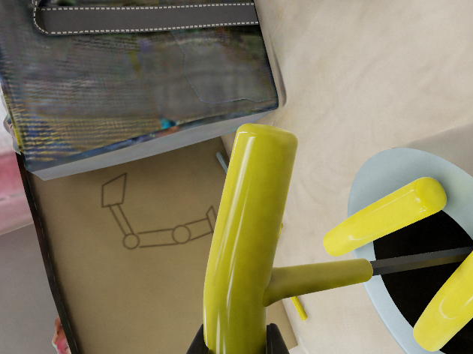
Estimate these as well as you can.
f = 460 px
What is the forward (approach-axis) distance from the jaw tips to the yellow handled hex key at column 407, row 203 in m? Round it. Format: JSON
Answer:
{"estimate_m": 0.04}
What lateral offset do the fingertips have to make up to be aligned with the yellow handled hex key at column 407, row 203 in m? Round it. Format: JSON Positive means right.
Answer:
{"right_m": 0.05}
What's the image-vertical offset of the yellow handled hex key at column 407, row 203 from the gripper's line in the wrist camera in m? Round it. Format: JSON Use signs: + is down.
Answer:
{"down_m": -0.03}
